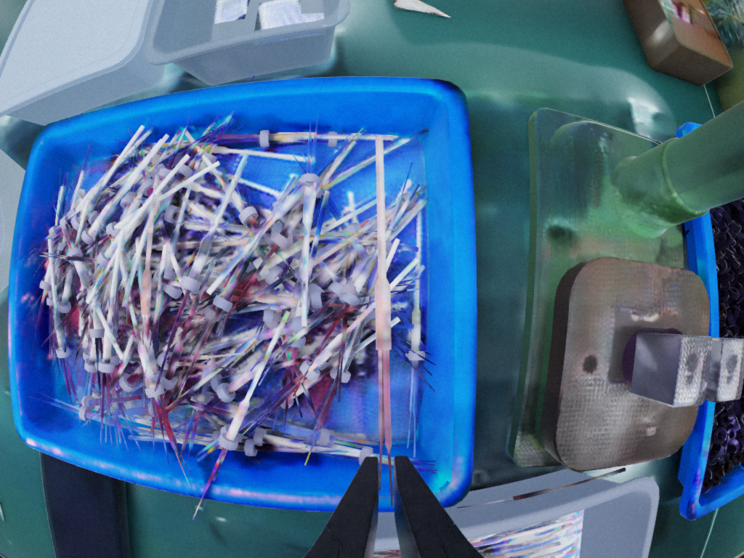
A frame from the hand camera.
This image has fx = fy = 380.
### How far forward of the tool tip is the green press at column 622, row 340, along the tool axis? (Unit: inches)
2.1 in

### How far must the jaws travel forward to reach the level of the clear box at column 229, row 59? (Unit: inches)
4.9 in

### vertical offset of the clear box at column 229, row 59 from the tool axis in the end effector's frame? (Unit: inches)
6.1 in up

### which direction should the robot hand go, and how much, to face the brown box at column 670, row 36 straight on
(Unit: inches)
8.7 in to the right, 8.2 in up

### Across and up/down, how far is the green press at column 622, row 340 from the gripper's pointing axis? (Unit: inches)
4.8 in to the right, 0.6 in up

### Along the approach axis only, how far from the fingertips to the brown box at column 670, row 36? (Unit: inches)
5.5 in

